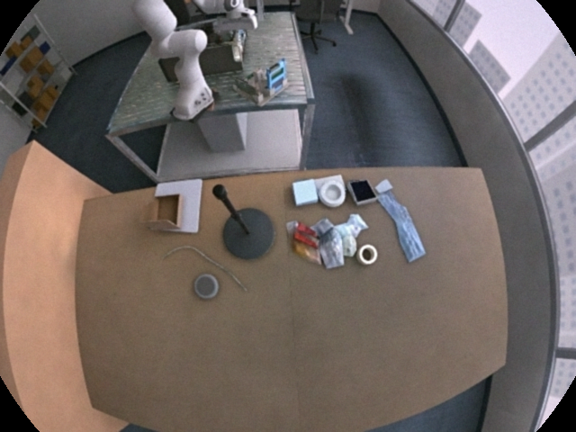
### How far off is the flat white slab at (193, 190) from whoever took this picture?
A. 3331mm
B. 926mm
C. 1756mm
B.

### How far off is the grey puck at (209, 289) from whoever took this picture?
A. 81mm
B. 795mm
C. 371mm
D. 173mm
B.

### How far off is the small open box at (363, 194) from whoever took this picture?
A. 1665mm
B. 5760mm
C. 3097mm
D. 895mm
D.

### How far off is the round white holder at (334, 198) from whoever took this picture?
A. 1771mm
B. 913mm
B.

### How far off is the stand at (241, 232) from whoever took this picture?
A. 861mm
B. 492mm
C. 161mm
D. 281mm
A.

### How far off is point (220, 369) from whoever took this picture?
A. 721mm
B. 404mm
A.

